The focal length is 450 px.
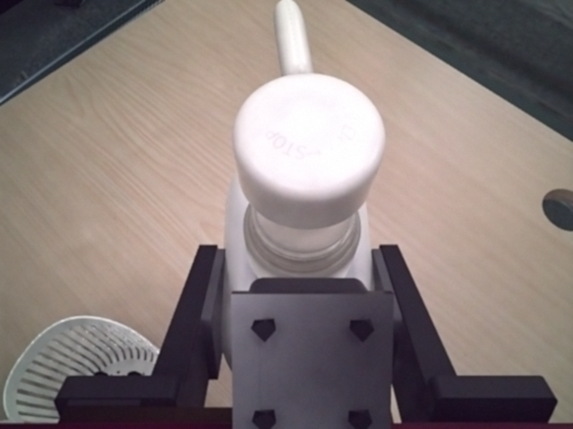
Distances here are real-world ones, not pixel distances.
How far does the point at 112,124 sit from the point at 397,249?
445mm

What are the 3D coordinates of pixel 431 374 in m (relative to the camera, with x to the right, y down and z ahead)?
(0.036, 0.039, 0.110)

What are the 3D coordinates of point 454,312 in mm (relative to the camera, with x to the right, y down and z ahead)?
(158, 92, 420)

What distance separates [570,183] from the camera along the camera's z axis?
481mm

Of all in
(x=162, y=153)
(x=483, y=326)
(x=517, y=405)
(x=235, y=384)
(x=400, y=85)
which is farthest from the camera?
(x=400, y=85)

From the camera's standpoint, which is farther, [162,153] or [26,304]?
[162,153]

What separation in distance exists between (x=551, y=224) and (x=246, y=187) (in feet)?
1.512

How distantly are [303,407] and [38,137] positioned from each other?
0.528 meters

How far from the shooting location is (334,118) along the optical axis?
0.089 metres

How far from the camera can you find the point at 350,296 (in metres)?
0.074

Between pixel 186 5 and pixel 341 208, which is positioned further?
pixel 186 5

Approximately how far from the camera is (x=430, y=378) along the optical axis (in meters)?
0.104

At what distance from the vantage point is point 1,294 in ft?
1.396

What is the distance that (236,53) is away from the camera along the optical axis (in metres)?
0.562

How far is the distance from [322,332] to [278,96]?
0.048 meters

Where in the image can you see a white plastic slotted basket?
(129, 364)

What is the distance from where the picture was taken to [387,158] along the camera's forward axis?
49.4cm

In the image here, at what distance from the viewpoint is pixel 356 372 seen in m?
0.075
